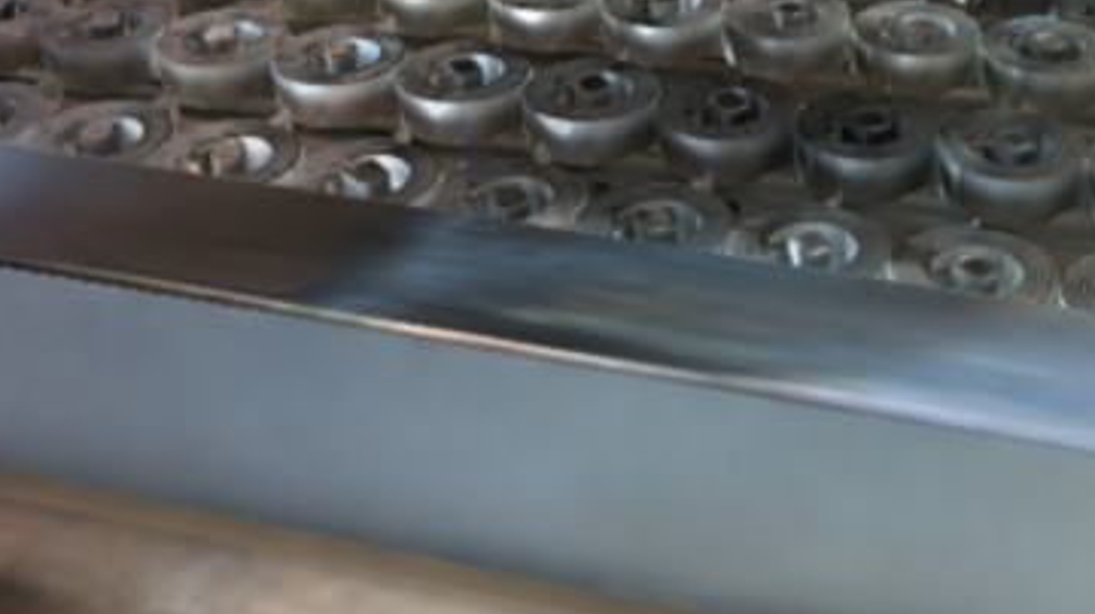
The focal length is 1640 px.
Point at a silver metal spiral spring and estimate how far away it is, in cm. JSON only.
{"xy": [786, 25], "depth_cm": 27.7}
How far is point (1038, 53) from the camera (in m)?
0.267
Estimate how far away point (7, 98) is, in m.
0.255
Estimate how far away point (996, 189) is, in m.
0.234
